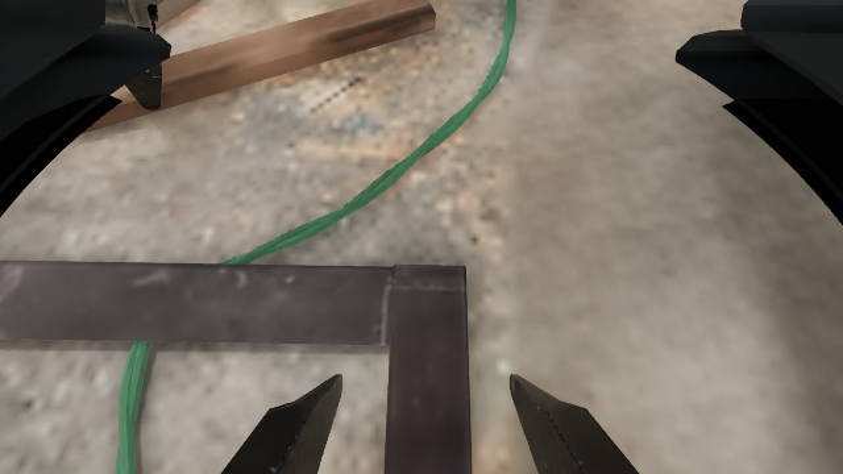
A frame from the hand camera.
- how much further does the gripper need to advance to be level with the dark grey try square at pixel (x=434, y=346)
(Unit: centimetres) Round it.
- 2 cm
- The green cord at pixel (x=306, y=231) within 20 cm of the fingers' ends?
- yes
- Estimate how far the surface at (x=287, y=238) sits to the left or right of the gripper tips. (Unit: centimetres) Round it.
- left by 7 cm
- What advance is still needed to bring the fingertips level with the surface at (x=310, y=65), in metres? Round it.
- 0.10 m
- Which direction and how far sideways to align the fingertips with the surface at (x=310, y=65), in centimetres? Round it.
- left by 7 cm
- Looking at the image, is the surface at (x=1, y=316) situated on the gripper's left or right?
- left
